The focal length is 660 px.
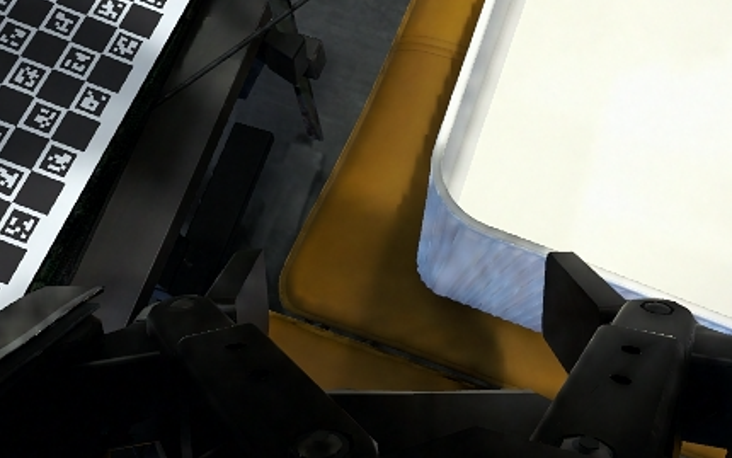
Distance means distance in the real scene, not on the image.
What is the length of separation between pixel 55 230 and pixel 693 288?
36.6cm

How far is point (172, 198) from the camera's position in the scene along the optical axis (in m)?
0.41

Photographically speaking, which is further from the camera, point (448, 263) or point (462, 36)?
point (462, 36)

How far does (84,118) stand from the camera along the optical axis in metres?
0.37

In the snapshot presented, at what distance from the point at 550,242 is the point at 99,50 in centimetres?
29.4

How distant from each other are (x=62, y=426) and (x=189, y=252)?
0.86m

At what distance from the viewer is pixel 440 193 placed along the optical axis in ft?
0.77

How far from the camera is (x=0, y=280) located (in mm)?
341

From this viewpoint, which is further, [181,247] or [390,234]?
[181,247]

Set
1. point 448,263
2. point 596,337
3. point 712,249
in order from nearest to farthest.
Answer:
1. point 596,337
2. point 448,263
3. point 712,249

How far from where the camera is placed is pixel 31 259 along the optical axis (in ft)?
1.14

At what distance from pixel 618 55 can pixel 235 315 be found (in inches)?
15.59

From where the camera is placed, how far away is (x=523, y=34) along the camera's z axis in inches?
17.31

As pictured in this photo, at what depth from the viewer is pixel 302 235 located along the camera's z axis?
42.5cm

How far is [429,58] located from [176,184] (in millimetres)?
202

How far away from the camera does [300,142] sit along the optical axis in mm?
1226

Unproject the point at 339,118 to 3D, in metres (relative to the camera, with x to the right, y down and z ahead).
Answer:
(-0.050, -0.212, 1.239)

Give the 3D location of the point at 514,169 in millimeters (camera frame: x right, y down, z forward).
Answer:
(94, -38, 412)

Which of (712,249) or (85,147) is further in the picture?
(712,249)

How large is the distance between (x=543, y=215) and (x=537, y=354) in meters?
0.09

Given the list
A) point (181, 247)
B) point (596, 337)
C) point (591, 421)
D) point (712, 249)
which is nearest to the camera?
point (591, 421)

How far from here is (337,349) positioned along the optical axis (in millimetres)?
378

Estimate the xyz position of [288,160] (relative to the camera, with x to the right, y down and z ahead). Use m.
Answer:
(-0.144, -0.128, 1.215)
